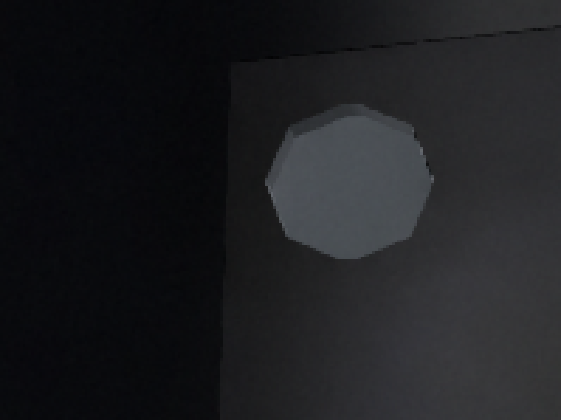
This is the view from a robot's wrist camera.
Question: distance camera the point at (362, 71)
(in cm)
Answer: About 9.5 cm

Question: i need the depth for the point at (54, 15)
(in cm)
Answer: About 9.7 cm

Question: Using depth, how far is the point at (94, 29) from the point at (280, 393) in cm?
Answer: About 1.9 cm

Question: Estimate the camera's range to the point at (424, 114). (in cm)
Answer: About 9.5 cm

Question: Depth reading at the point at (94, 29) in cm?
Answer: About 9.7 cm

Question: In three-dimensional space, how far apart are the point at (150, 393) and the point at (362, 71) in cm?
Answer: About 1.7 cm

